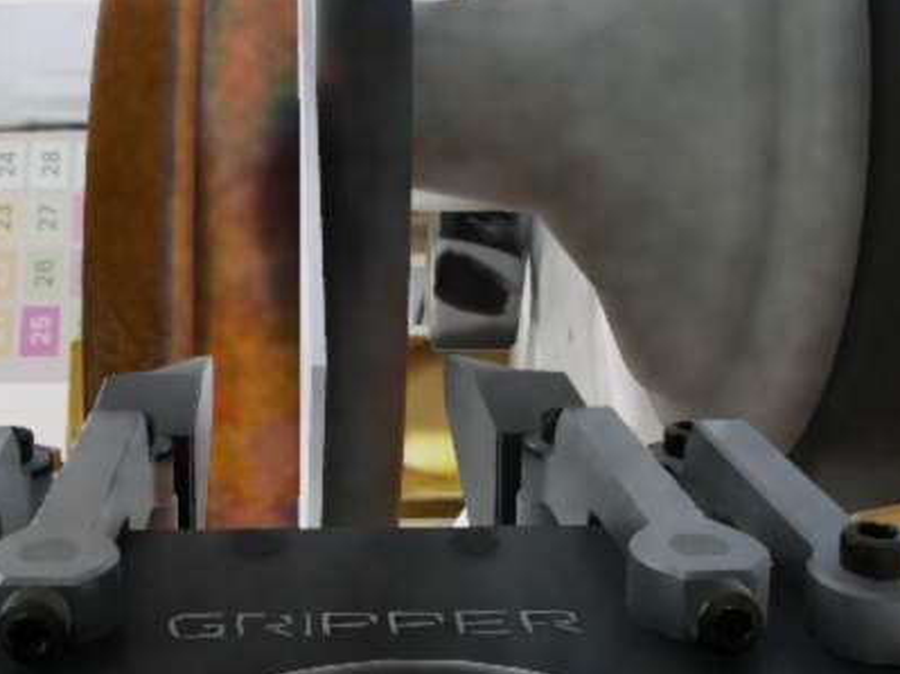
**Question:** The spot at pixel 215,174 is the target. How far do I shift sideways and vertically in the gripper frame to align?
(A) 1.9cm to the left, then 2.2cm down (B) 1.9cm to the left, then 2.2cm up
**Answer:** (B)

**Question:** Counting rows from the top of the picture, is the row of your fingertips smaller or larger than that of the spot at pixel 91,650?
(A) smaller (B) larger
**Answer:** (A)

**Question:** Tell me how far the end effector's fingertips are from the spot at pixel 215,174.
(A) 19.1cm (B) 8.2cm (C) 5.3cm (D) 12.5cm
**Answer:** (C)

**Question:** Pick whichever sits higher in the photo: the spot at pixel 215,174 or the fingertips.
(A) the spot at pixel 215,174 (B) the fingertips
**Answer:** (A)

